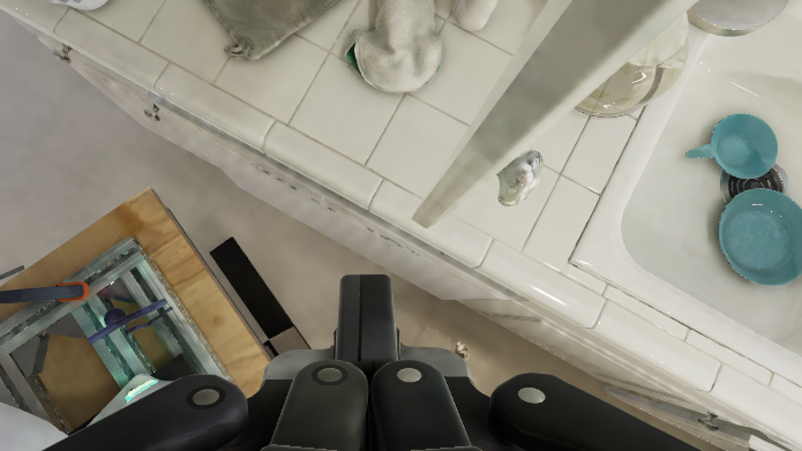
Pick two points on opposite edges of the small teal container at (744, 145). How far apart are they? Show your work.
True span: about 10.3 cm
Opposite edges: (712, 133), (776, 158)
Span in pixels = sqrt((776 - 712)^2 + (158 - 133)^2) = 69 px
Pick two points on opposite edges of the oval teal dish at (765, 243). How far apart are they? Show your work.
True span: about 14.5 cm
Opposite edges: (759, 188), (759, 284)
Span in pixels = 284 - 188 = 96 px
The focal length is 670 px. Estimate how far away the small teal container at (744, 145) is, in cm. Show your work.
Depth = focal length * true span / span in pixels = 670 * 10.3 / 69 = 100.0 cm
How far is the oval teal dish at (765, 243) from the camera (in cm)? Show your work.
Depth = focal length * true span / span in pixels = 670 * 14.5 / 96 = 101.2 cm
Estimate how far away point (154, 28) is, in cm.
87.6
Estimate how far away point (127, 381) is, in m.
0.829
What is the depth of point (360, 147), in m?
0.853
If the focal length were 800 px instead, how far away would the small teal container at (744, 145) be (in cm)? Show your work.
Depth = focal length * true span / span in pixels = 800 * 10.3 / 69 = 119.4 cm
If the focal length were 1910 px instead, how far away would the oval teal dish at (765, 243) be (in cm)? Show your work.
Depth = focal length * true span / span in pixels = 1910 * 14.5 / 96 = 288.5 cm
